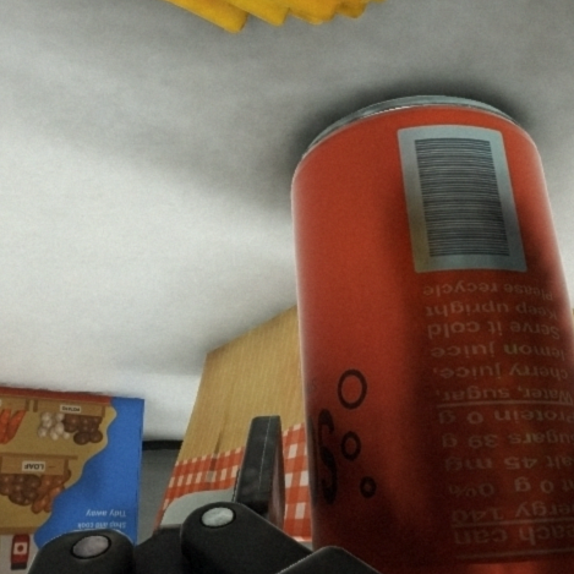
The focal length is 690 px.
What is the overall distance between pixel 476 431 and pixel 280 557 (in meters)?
0.048

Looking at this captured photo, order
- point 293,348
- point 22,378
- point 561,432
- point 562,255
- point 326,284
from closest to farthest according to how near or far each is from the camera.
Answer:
point 561,432 → point 326,284 → point 562,255 → point 293,348 → point 22,378

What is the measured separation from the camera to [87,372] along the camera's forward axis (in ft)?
1.343

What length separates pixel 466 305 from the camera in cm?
13.6

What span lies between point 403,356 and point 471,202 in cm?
3.6

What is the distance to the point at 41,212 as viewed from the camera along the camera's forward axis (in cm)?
21.2

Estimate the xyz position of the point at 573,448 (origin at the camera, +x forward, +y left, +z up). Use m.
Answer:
(0.132, -0.055, -0.031)

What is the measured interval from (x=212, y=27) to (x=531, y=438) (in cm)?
10.1

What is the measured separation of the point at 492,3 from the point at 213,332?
0.235 meters

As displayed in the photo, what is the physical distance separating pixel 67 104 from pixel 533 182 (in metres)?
0.109

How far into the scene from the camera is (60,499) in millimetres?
430

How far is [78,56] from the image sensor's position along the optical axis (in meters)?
0.145

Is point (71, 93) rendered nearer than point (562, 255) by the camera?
Yes

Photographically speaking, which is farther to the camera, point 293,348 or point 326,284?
point 293,348

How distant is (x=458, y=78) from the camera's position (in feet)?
0.511

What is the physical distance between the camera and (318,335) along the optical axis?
0.153 meters

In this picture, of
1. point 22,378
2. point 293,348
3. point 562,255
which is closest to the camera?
point 562,255

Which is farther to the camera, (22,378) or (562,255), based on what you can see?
(22,378)

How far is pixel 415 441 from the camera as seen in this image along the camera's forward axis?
130mm

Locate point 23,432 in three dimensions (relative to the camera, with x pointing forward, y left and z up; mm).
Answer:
(427, 159, -88)

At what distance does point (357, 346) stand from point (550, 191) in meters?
0.105

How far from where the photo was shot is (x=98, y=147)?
0.585 ft

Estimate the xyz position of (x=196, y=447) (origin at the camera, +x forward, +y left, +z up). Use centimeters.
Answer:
(34.1, 4.4, -7.8)
